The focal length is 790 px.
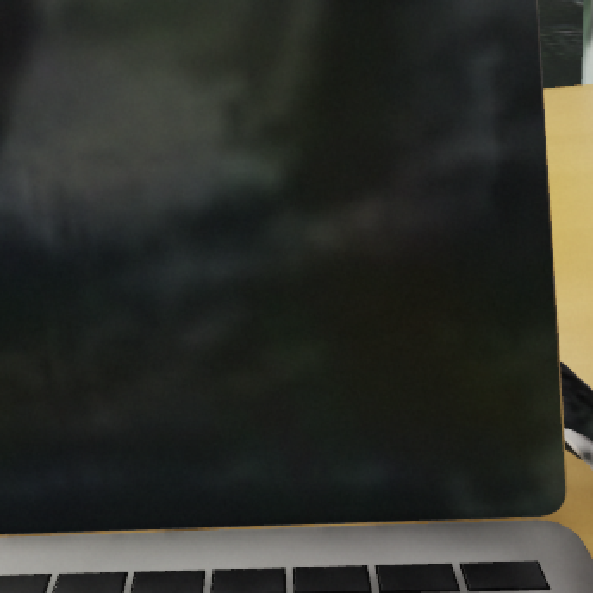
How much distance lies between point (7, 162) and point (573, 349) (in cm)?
24.3

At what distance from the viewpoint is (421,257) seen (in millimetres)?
220

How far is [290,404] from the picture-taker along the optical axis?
0.754 ft

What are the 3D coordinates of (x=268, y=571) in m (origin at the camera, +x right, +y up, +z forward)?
(-0.009, -0.071, 0.224)

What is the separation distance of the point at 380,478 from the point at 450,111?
0.10 m

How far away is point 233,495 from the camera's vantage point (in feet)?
0.78

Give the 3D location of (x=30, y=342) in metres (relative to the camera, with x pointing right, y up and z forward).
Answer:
(-0.076, -0.013, 0.224)

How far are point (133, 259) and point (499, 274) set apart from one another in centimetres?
9.8

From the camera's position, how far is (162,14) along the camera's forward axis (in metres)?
0.20

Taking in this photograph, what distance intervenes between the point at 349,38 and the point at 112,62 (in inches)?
2.49

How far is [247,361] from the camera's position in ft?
0.74

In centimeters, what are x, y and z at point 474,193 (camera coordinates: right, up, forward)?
(4.6, 2.8, 21.5)

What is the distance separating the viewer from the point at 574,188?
1.764ft

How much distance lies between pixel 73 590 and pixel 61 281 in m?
0.08

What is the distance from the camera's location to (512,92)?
0.684 ft

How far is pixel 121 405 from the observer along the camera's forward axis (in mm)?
229

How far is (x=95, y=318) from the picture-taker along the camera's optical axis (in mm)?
222
